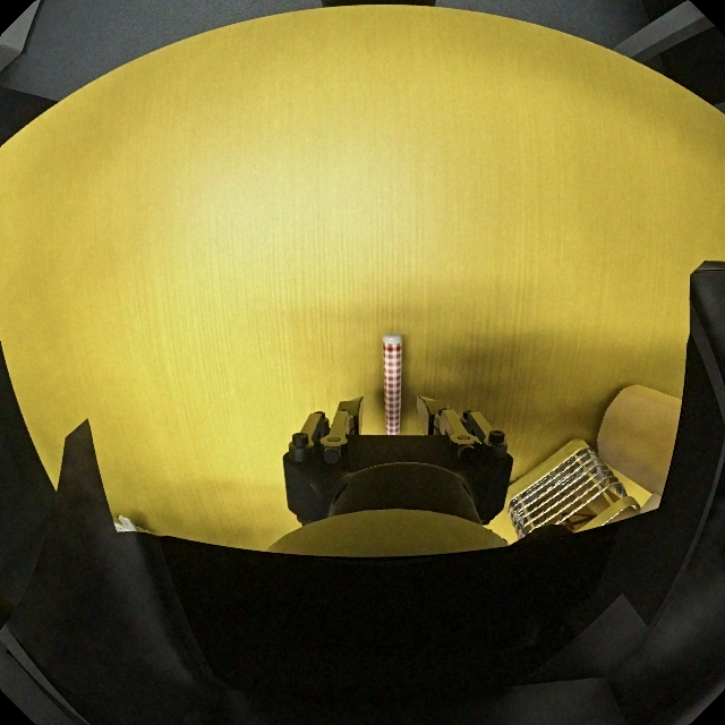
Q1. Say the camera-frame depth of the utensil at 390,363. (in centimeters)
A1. 24.1

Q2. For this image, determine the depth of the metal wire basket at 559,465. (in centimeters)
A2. 25.6

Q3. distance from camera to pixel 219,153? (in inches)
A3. 8.1

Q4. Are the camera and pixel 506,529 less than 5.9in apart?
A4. No.

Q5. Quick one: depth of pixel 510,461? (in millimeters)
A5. 120

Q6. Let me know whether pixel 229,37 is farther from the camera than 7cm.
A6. Yes.

